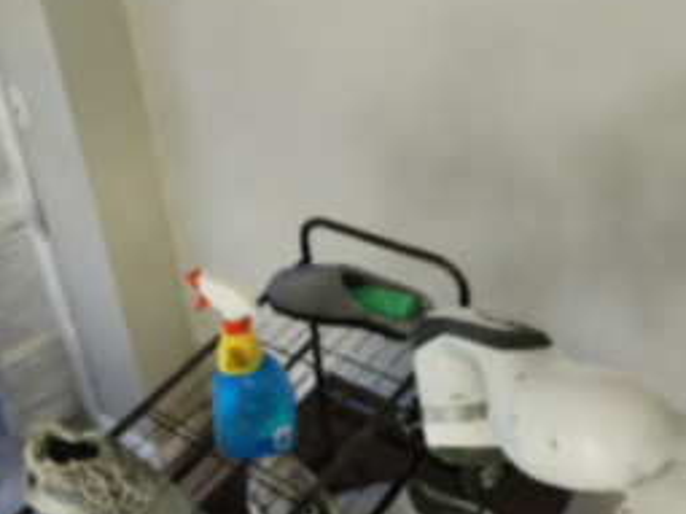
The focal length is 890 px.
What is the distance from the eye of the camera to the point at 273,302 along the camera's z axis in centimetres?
137.2

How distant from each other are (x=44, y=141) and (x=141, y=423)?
911 mm

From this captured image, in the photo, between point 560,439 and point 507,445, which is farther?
point 507,445

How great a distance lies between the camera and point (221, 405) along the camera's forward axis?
3.662 ft

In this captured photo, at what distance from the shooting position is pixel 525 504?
1.47 m

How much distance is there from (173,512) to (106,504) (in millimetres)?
79

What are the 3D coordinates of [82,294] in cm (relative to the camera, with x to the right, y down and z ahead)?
(-70.6, 10.4, 233.0)

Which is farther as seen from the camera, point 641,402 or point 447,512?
point 447,512

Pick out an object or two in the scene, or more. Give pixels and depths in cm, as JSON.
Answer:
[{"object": "grey slipper", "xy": [297, 286], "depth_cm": 134.0}, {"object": "grey sneaker", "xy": [117, 480], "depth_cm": 102.3}]

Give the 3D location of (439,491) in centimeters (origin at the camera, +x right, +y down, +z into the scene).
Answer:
(15.1, 37.9, 149.5)

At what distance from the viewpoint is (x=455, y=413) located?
3.433ft

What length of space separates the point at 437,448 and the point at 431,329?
137 millimetres

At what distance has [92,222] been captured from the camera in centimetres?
208.4

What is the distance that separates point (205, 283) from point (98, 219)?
1.12m

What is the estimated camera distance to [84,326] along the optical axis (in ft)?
7.96

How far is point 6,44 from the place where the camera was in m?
1.91

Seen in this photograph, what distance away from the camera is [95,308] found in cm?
232.0

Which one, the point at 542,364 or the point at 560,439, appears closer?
the point at 560,439
